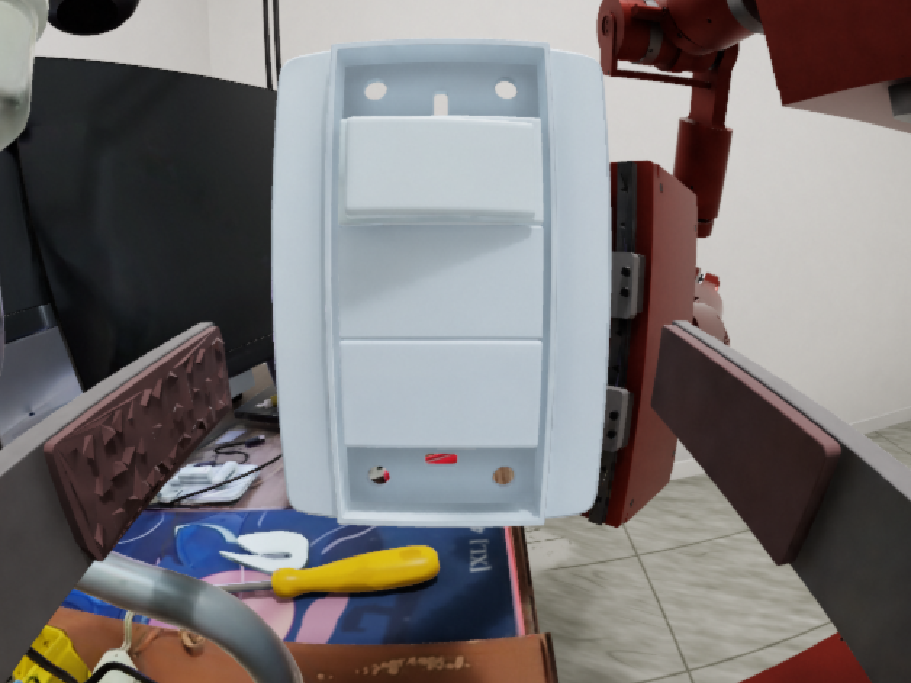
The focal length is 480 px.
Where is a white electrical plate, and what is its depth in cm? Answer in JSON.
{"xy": [486, 283], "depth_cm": 9.7}
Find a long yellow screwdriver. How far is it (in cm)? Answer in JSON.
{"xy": [408, 566], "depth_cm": 25.9}
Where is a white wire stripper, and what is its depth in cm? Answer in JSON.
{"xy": [271, 551], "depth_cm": 30.8}
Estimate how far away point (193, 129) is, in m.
0.435
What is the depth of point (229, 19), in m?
1.220
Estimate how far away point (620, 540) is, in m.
1.332
